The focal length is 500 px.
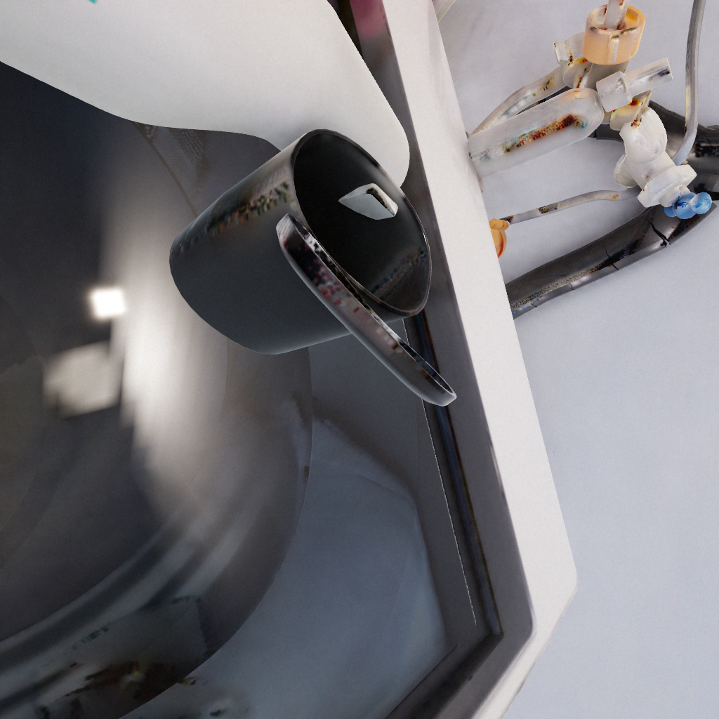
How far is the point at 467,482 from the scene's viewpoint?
274 millimetres

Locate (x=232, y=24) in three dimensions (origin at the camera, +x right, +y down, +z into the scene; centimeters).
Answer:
(-3.5, -9.1, 13.5)

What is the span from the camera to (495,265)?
38.2 centimetres

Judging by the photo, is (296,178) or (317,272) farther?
(296,178)

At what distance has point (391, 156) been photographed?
0.236 meters

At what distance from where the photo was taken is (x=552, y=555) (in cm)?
34.1

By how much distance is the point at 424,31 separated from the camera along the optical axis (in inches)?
14.82

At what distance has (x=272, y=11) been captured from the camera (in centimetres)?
14.2

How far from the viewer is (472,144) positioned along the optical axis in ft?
1.260

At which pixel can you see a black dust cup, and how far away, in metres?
(323,227), 0.189 metres

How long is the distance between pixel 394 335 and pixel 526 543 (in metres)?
0.232

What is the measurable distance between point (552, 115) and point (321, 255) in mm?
298

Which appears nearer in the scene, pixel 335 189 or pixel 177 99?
pixel 177 99

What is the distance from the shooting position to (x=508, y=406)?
339 millimetres

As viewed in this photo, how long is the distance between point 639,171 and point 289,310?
349 mm

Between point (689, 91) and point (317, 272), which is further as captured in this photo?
point (689, 91)

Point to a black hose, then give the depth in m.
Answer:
(607, 250), 0.476 m

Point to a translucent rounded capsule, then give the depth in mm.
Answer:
[519,146], 364 mm

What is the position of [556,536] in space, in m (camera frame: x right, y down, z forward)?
(0.141, 0.126, 0.355)

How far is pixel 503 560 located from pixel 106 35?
0.961 feet
